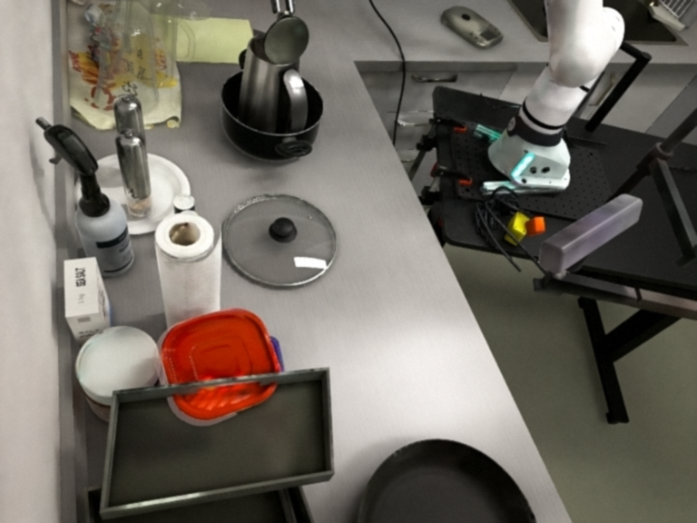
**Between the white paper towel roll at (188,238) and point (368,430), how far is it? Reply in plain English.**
The actual distance between point (368,430) and the white paper towel roll at (188,238) is close to 46.2 centimetres.

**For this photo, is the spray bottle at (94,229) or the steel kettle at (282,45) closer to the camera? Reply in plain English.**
Between the spray bottle at (94,229) and the steel kettle at (282,45), the lens is nearest to the spray bottle.

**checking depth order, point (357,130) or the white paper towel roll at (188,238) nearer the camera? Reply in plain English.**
Weighing point (357,130) against the white paper towel roll at (188,238) for camera distance, the nearer is the white paper towel roll at (188,238).

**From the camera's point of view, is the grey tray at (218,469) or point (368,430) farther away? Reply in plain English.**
For point (368,430) versus the grey tray at (218,469), the deeper object is point (368,430).

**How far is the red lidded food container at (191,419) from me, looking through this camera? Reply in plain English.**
Seen from the camera, the red lidded food container at (191,419) lies at a depth of 69.7 centimetres.

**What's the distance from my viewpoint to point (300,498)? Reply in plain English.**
Point (300,498) has a depth from the camera of 75.6 centimetres.

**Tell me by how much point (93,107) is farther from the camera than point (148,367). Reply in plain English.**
Point (93,107) is more remote from the camera than point (148,367) by 43.3 centimetres.

